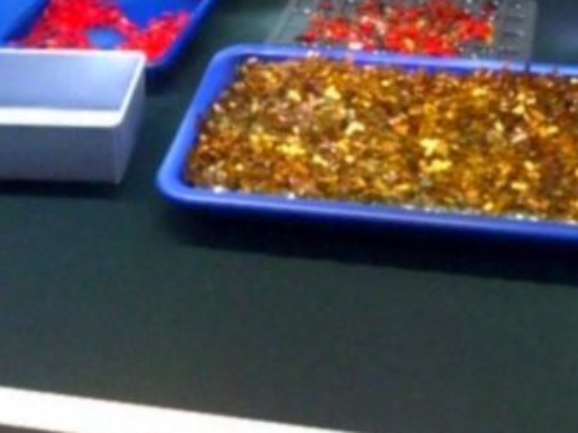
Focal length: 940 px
Prompt: depth check: the surface at (206,176) vs the surface at (527,69), which is farther
Response: The surface at (527,69).

Prompt: how far is it the surface at (109,118) to the surface at (446,195)
Response: 13.1 inches.

Prompt: Compared with the surface at (31,428), is the surface at (109,118) closer to the camera? True or false?
Response: False.

Prompt: Tell me the distance between the camera and the surface at (123,123).
Response: 30.5 inches.

Prompt: How far does the surface at (527,69) sit from the surface at (206,176)?
Response: 12.7 inches.

Prompt: how far away is the surface at (123,123) from the surface at (456,219)
Response: 11.2 inches.

Prompt: Range to the surface at (446,195)?
Response: 28.2 inches.

Prompt: Estimate how far from the lens the surface at (456,219) is.
Response: 27.1 inches.

